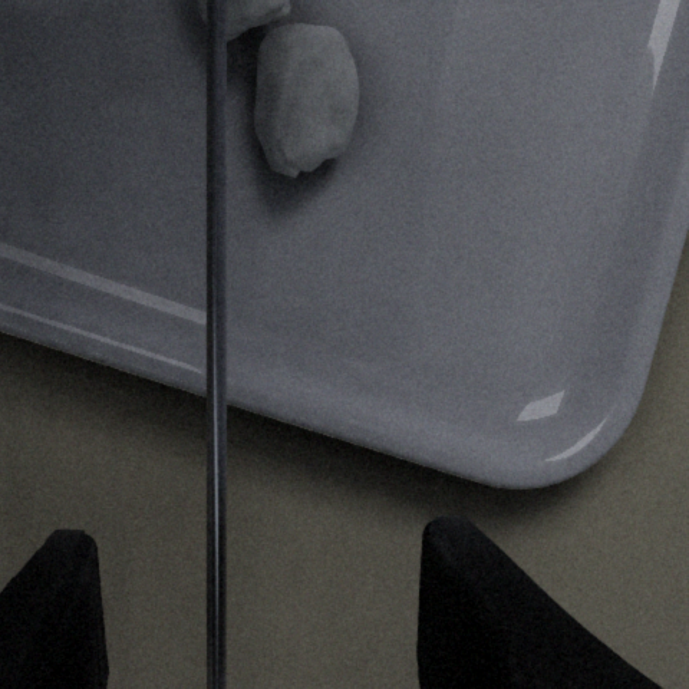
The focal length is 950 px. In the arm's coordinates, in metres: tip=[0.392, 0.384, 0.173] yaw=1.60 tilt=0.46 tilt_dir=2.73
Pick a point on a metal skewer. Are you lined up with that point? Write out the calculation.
Metal skewer: at (218, 480)
Spot straight below the gripper: (174, 502)
Gap right in the image: about -0.005 m, after correcting for the viewing angle (in raw pixels, the point is right of the landing spot)
Gap up in the image: about 0.013 m
Image right, in the arm's axes = (cos(yaw), sin(yaw)) = (cos(1.60), sin(1.60)) = (-0.029, 1.000)
Image up, in the arm's axes = (-sin(yaw), cos(yaw)) = (-1.000, -0.029)
Move = gap right * image right + gap up * image up = -0.005 * (-0.029, 1.000) + 0.013 * (-1.000, -0.029) = (-0.013, -0.005) m
Target = tip + move = (0.392, 0.384) + (-0.013, -0.005) = (0.379, 0.379) m
Length of the move = sqrt((-0.013)^2 + (-0.005)^2) = 0.014 m
Lined up (within 0.02 m)? 0.014 < 0.02, so yes
